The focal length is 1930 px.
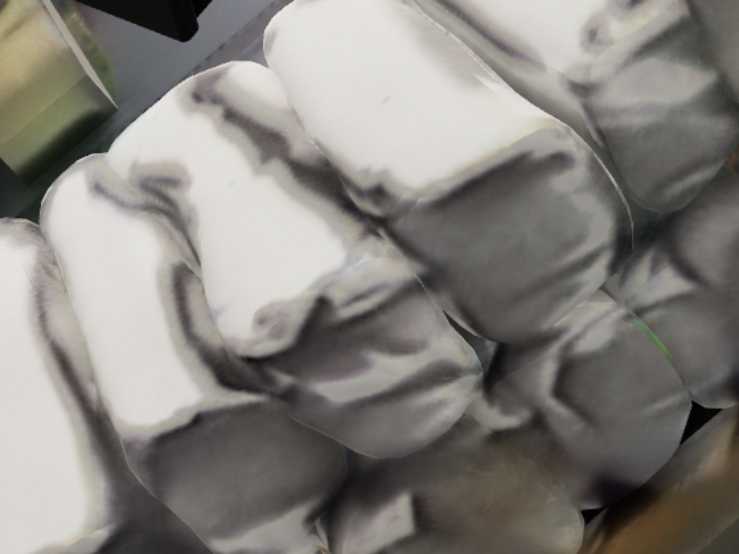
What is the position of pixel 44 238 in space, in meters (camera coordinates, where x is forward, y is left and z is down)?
(0.734, 0.124, -0.015)

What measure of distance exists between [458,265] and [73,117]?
0.591 metres

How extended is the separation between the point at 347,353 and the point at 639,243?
0.112 metres

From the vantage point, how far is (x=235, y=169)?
664 mm

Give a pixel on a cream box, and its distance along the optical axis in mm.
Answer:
[54, 102], 1131 mm

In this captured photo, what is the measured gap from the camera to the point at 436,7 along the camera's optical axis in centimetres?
68.3

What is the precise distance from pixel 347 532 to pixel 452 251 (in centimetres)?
9.6

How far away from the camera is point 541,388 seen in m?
0.613

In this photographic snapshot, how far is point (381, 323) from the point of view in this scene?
584 mm

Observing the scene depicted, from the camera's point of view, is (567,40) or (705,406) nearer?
(567,40)

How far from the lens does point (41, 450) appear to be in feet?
2.011

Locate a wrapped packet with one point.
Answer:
(358, 78)

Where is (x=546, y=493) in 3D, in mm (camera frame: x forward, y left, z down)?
(628, -58, 71)

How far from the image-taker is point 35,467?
1.995ft

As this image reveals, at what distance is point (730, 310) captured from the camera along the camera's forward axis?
0.633 meters

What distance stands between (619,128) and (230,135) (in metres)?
0.153

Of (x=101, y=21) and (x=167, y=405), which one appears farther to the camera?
(x=101, y=21)

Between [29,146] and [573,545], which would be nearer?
[573,545]

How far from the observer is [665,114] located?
1.974 ft
